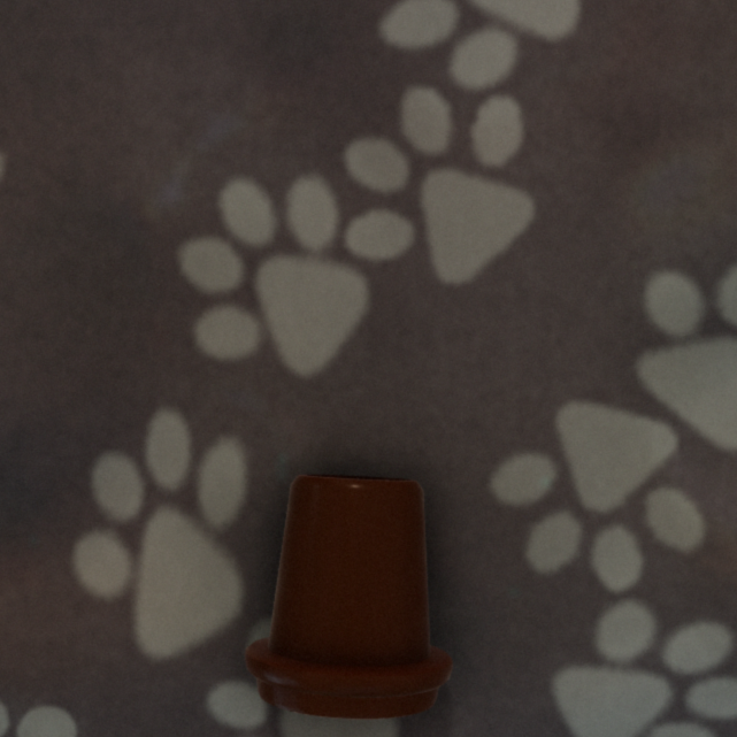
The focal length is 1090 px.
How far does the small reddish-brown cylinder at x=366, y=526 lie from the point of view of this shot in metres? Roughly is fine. Around 0.15 m.
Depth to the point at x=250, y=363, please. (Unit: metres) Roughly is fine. I'd estimate 0.17 m.
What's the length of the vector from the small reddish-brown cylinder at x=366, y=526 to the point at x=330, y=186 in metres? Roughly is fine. It's about 0.05 m.
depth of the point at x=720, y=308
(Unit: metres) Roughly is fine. That's 0.17 m.
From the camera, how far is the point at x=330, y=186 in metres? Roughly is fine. Roughly 0.17 m from the viewpoint.
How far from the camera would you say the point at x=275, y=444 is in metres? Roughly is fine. Depth: 0.17 m.
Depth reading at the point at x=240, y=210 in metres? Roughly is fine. About 0.17 m.
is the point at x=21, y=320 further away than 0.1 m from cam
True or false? true
